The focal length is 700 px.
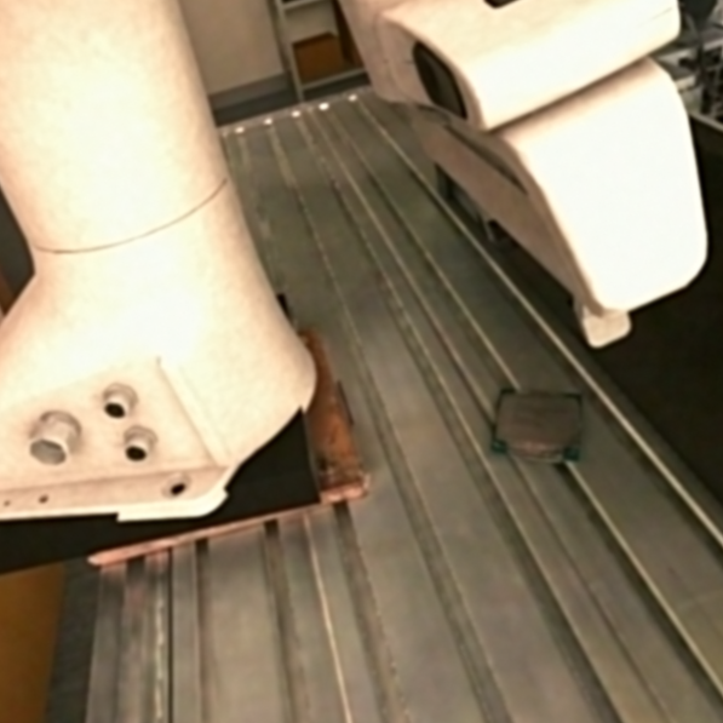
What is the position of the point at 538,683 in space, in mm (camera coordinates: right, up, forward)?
(70, -129, 311)

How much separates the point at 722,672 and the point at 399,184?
491mm

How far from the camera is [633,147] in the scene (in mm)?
211

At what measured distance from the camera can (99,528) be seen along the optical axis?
0.367 meters

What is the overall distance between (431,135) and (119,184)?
0.525 feet

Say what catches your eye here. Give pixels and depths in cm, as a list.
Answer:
- cpu (544, 437): 40.3 cm

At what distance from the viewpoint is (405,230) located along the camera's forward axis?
2.068 ft

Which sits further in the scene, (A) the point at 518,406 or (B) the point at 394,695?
(A) the point at 518,406

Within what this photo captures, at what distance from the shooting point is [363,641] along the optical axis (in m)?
0.334

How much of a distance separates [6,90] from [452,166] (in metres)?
0.205

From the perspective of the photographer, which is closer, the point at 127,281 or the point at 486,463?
the point at 127,281

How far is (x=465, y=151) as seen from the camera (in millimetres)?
302

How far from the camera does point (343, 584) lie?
35.8cm

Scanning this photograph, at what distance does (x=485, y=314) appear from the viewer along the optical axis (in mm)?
503

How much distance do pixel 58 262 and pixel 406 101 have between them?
176 millimetres

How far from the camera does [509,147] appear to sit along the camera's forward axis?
21.5 centimetres

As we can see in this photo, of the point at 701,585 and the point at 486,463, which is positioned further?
the point at 486,463

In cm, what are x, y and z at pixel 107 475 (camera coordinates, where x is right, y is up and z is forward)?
(-14.0, -6.2, 37.8)
